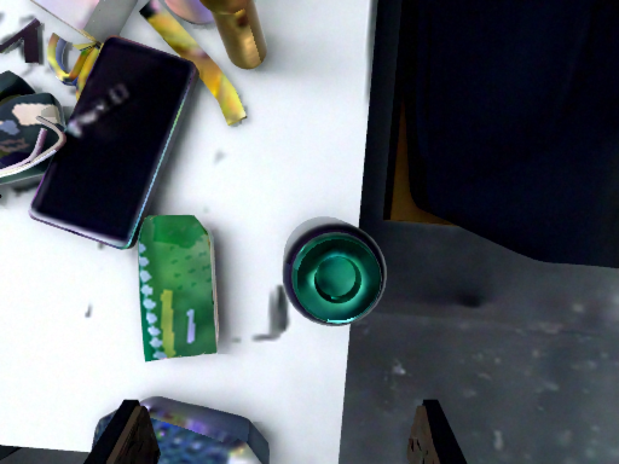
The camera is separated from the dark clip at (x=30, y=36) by 10 inches.
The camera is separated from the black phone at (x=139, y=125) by 10 inches.
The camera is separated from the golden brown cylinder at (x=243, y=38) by 9 inches.
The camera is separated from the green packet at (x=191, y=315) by 9 inches.
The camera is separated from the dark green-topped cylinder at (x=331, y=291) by 6 inches.
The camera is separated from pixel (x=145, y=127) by 10 inches.
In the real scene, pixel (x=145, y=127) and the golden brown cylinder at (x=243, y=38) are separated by 4 inches, point to point.
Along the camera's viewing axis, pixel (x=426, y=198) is 29 inches out.
